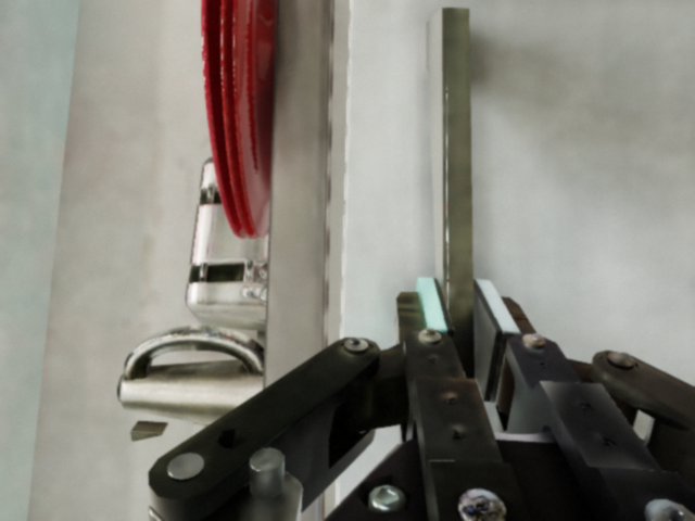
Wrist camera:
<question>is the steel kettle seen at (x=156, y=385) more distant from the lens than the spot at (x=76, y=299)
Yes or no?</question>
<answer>No.</answer>
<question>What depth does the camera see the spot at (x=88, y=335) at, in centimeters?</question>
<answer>98.8</answer>
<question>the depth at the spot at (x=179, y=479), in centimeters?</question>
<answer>8.2</answer>
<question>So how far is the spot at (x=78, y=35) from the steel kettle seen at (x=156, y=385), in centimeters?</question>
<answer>78.8</answer>
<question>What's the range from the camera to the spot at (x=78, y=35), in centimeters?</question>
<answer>107.9</answer>
